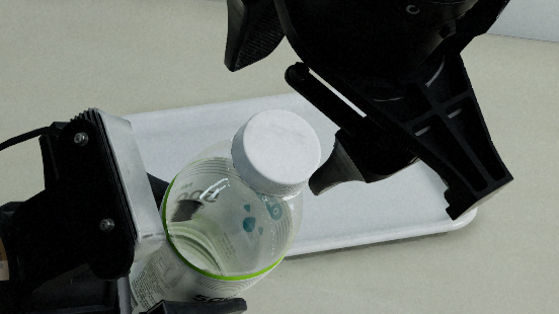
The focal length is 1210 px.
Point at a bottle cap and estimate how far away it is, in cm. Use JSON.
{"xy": [265, 153], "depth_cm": 54.9}
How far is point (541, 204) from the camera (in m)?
0.901
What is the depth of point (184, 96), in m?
1.027
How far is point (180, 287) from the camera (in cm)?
64.4
